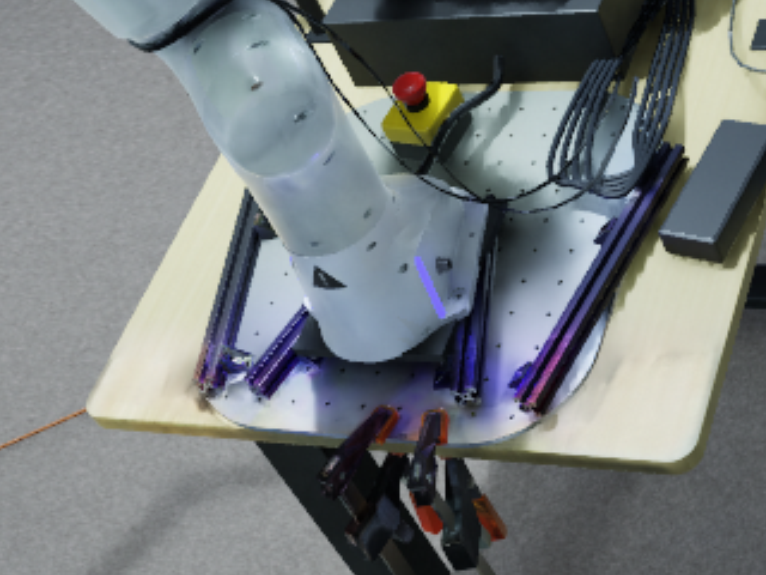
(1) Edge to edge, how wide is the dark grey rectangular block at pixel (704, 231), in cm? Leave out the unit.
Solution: 7
